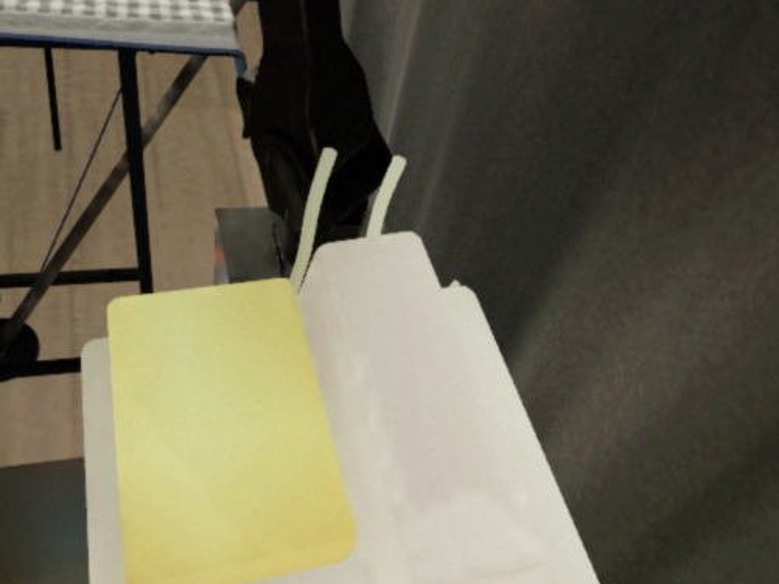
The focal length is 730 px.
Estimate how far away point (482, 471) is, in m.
0.197
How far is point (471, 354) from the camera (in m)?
0.254
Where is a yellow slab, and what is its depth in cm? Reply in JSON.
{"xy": [226, 353], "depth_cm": 23.0}
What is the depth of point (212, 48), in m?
0.733
